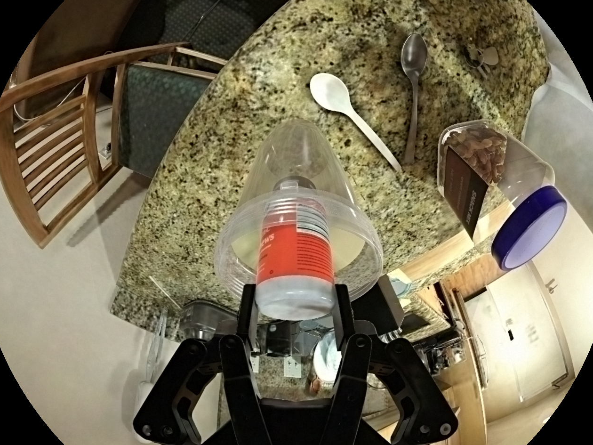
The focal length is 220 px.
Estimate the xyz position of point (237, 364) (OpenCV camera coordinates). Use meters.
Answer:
(-0.026, 0.063, 0.082)

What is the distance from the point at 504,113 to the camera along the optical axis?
199 mm

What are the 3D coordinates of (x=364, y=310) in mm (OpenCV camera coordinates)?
(183, 238, 547)

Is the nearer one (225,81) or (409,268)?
(225,81)

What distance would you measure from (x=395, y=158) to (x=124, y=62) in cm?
75.3

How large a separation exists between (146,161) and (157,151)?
72mm

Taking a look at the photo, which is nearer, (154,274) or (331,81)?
(331,81)

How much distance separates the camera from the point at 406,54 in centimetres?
17.1

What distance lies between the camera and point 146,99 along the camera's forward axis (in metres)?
0.465

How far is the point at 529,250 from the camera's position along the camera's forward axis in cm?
14.9

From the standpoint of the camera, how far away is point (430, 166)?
27.9 cm

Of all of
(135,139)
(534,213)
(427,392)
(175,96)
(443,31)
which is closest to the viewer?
(427,392)

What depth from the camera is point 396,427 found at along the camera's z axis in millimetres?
66

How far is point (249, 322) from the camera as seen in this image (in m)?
0.104

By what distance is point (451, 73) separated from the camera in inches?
7.10

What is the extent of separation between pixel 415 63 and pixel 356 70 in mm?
73

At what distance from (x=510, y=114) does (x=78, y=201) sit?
42.89 inches
